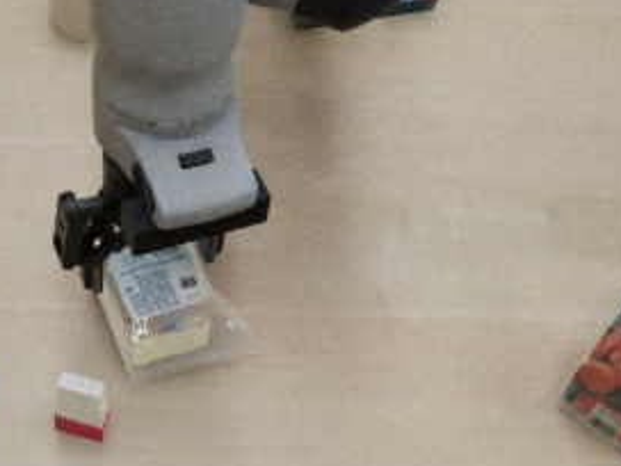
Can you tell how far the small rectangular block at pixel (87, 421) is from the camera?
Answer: 75.7 cm.
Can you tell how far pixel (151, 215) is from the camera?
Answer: 64.0 cm.
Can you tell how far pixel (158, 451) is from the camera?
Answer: 78.1 cm.
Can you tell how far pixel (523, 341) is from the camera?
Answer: 89.6 cm.
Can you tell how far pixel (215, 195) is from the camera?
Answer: 63.2 cm.
